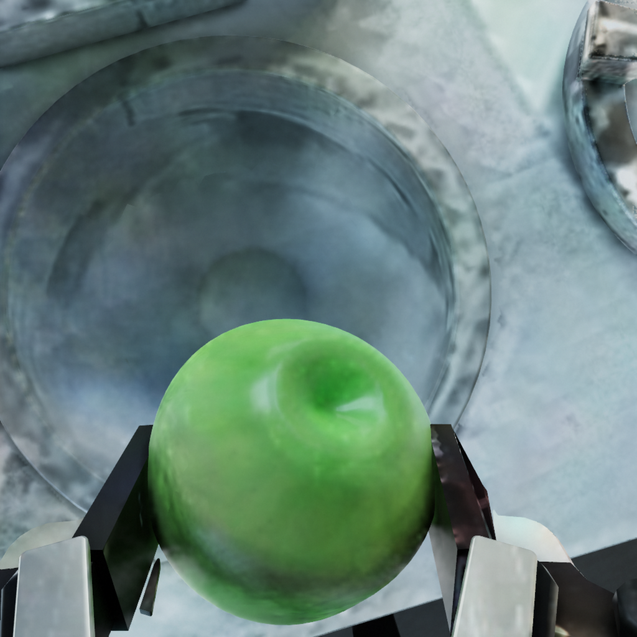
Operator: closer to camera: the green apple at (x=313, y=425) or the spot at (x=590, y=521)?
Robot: Looks like the green apple at (x=313, y=425).
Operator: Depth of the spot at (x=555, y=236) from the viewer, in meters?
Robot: Around 0.187 meters.
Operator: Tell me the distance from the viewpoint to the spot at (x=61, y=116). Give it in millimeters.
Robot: Around 183 millimeters.
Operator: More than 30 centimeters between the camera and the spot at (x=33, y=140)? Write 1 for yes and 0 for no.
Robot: 0
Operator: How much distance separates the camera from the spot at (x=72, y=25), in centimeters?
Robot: It's 17.5 centimeters away.
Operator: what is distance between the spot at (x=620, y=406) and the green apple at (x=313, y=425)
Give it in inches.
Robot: It's about 5.0 inches.
